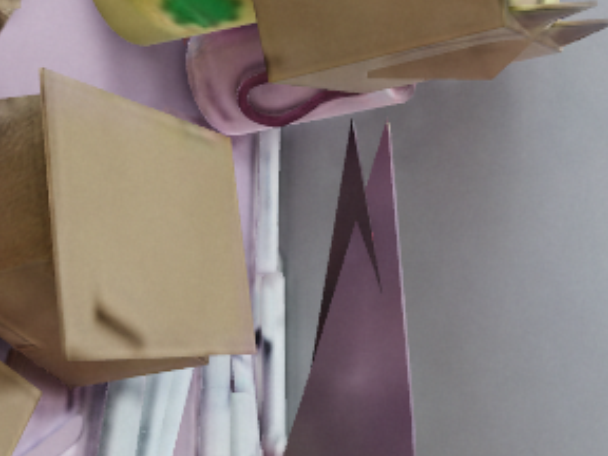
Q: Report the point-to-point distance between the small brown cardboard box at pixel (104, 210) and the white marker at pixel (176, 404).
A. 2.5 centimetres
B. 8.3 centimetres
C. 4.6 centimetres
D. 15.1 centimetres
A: D
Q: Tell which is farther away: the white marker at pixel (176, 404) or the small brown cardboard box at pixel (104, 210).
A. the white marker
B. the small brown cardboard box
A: A
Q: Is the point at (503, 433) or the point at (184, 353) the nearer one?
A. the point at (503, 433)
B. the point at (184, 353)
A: B
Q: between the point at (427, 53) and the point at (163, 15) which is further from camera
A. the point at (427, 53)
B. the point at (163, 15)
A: B
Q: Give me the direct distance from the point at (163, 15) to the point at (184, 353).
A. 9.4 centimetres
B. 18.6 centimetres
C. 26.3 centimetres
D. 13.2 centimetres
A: B
